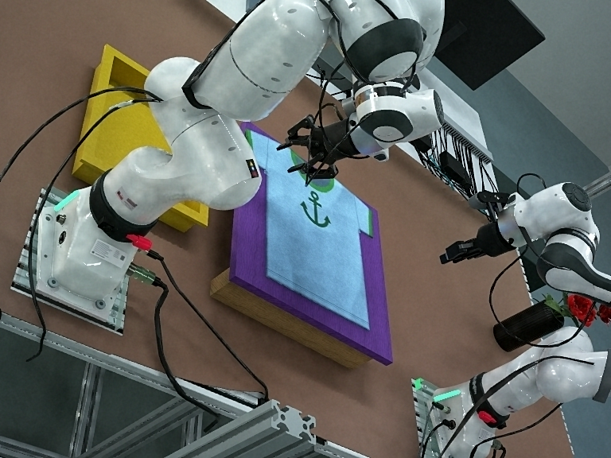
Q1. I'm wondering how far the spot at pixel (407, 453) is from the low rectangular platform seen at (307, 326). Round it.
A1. 0.4 meters

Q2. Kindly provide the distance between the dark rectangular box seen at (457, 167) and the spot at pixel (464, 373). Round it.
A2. 1.0 meters

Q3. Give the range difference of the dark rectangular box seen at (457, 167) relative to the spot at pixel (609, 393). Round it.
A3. 1.2 meters

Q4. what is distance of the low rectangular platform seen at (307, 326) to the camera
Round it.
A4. 1.6 meters

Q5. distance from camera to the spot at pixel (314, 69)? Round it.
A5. 2.4 meters

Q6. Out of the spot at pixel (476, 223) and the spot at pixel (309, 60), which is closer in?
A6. the spot at pixel (309, 60)

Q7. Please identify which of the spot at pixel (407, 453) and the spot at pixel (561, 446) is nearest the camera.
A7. the spot at pixel (407, 453)

